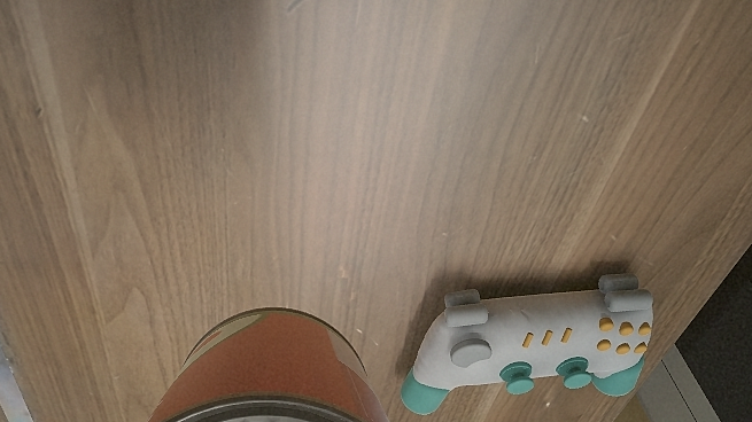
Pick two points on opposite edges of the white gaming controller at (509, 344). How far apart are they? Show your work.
Real span ≈ 13.5 cm
Opposite edges: (418, 354), (650, 331)
Span in the image = √((650 - 418)² + (354 - 331)²) = 233 px
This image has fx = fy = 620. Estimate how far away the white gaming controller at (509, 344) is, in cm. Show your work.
Depth = focal length · real span / span in the image = 620 · 13.5 / 233 = 35.9 cm
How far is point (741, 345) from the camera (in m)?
0.674
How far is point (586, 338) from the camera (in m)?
0.360
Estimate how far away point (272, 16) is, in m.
0.265
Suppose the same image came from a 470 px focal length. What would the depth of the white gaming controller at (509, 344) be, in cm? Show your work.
Depth = focal length · real span / span in the image = 470 · 13.5 / 233 = 27.2 cm
